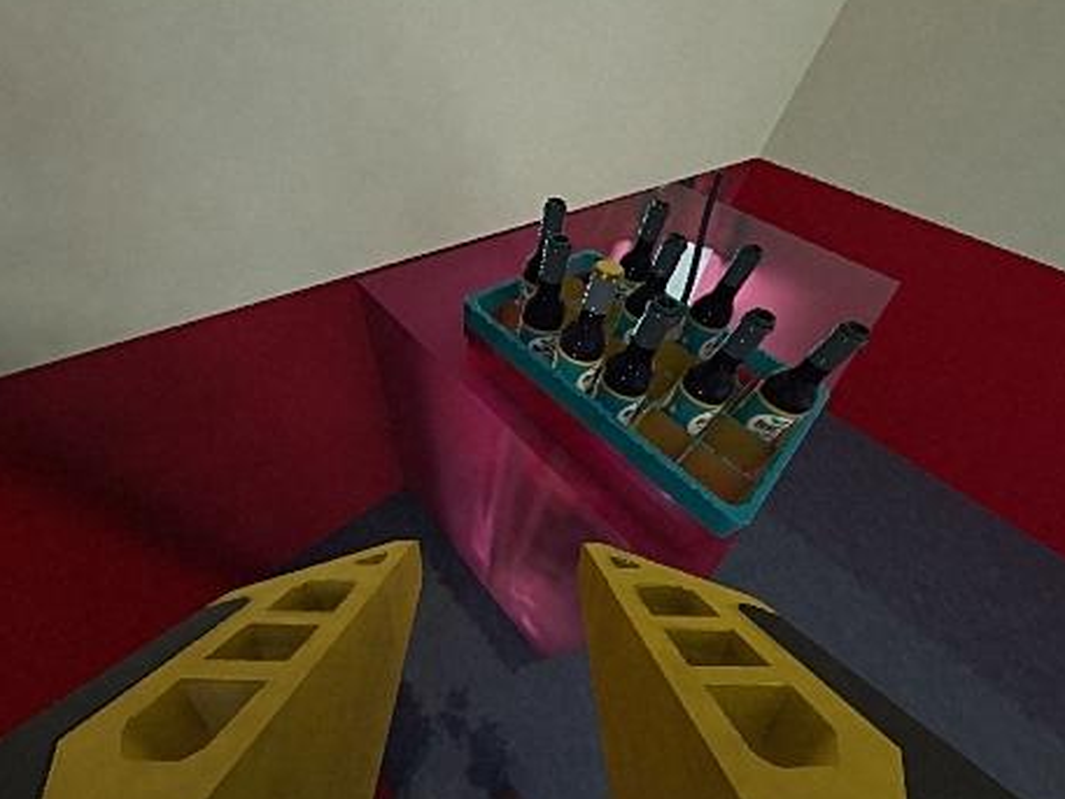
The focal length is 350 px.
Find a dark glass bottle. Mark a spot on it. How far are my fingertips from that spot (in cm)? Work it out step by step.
Where the fingertips would meet: at (499, 562), depth ~ 9.1 cm
Dark glass bottle: at (576, 364), depth ~ 38.2 cm
Forward = object depth - fingertip depth = 38.2 - 9.1 = 29.1 cm
Right of the fingertips ~ 7.1 cm
Down from the fingertips ~ -9.4 cm
Total distance = sqrt(forward**2 + right**2 + down**2) = sqrt(29.1**2 + 7.1**2 + (-9.4)**2) = 31.4 cm
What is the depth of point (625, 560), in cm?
7.7
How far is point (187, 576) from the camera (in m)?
0.526
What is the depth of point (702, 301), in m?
0.446
